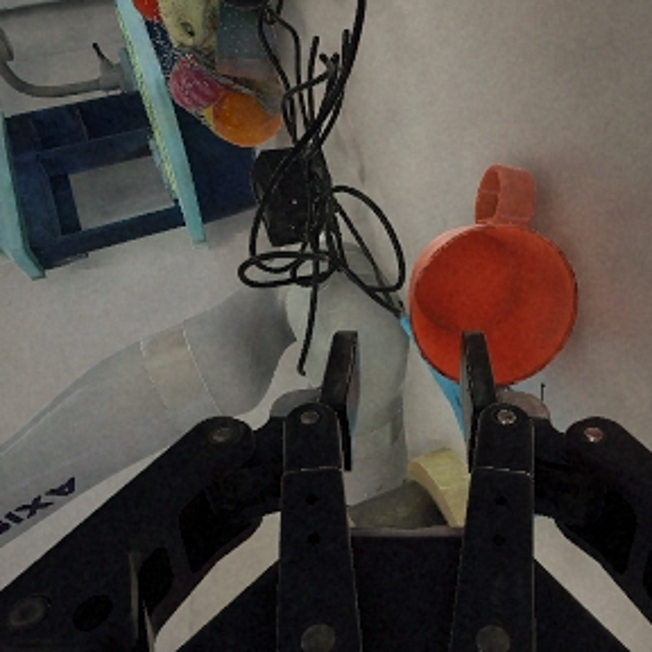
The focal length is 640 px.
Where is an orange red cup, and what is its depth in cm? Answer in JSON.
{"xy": [515, 284], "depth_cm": 25.7}
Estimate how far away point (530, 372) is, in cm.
22.5
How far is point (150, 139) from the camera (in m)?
0.861
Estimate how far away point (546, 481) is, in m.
0.140
